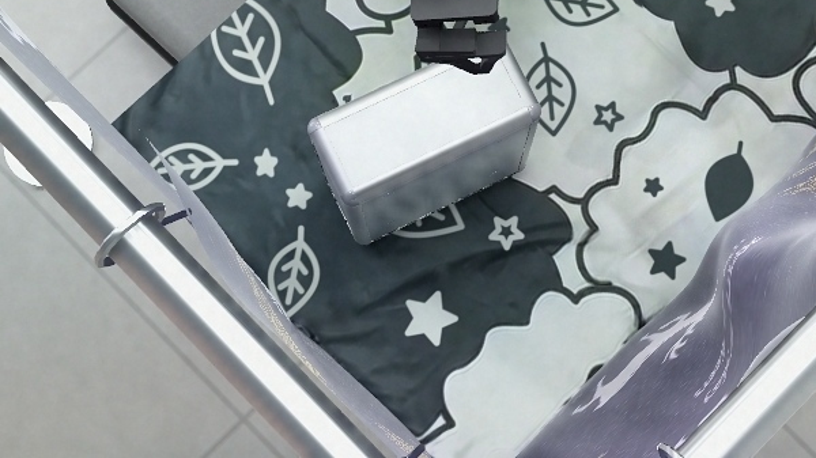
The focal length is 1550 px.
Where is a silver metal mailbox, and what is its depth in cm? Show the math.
Pixel: (378, 136)
Edge pixels: (329, 186), (531, 89)
Size in the image = sqrt((531 - 329)**2 + (186 - 89)**2) = 224 px
Actual size ~ 21.7 cm
Depth = focal length * actual size / size in the image = 1550 * 21.7 / 224 = 150.2 cm
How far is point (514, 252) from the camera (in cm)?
176.9
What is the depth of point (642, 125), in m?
1.806
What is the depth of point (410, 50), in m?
1.809
